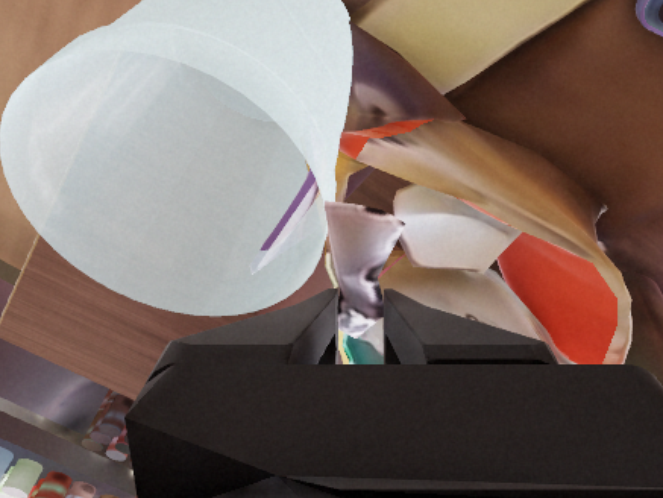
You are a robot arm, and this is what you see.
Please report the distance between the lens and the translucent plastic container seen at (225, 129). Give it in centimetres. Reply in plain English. Close to 33.5 cm.
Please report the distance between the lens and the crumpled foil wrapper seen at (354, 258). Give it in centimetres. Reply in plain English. Close to 13.5 cm.
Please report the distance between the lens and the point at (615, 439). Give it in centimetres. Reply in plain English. Close to 6.4 cm.
